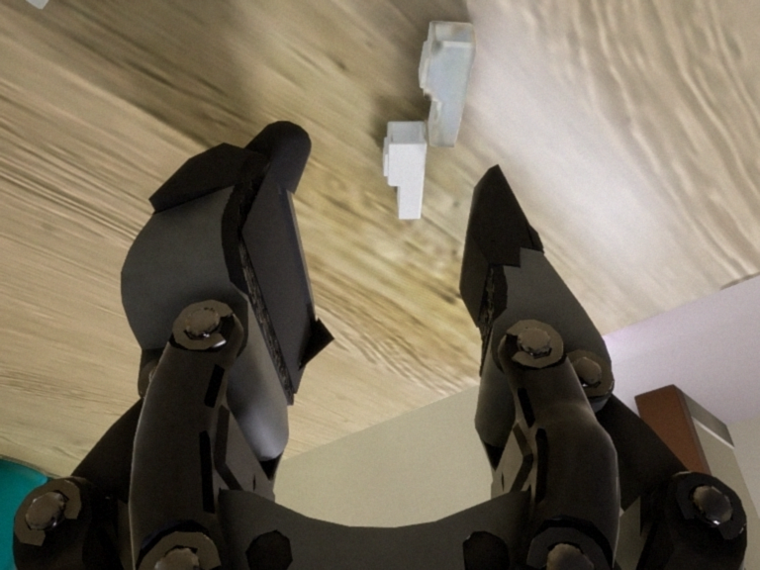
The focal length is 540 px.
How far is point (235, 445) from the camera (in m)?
0.077
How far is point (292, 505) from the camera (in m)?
0.604
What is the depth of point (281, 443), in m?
0.109
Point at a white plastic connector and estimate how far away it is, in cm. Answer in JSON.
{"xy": [398, 161], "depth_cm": 13.0}
